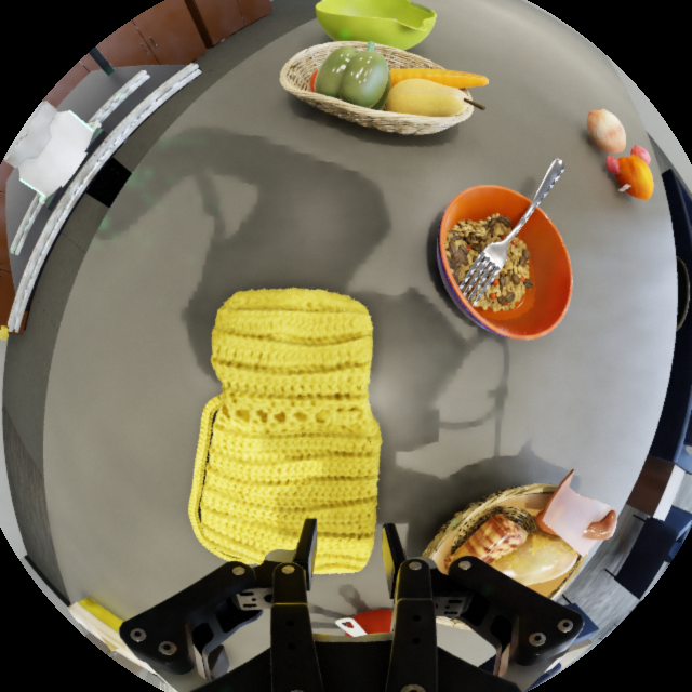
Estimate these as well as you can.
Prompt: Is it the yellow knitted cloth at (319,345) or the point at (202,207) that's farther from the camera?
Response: the point at (202,207)

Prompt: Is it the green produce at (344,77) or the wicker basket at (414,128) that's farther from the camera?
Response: the wicker basket

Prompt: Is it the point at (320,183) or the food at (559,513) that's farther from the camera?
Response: the point at (320,183)

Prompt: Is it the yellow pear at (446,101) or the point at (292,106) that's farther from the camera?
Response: the point at (292,106)

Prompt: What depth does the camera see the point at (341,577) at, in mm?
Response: about 224 millimeters

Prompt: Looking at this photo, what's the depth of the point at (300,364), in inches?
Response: about 8.1 inches

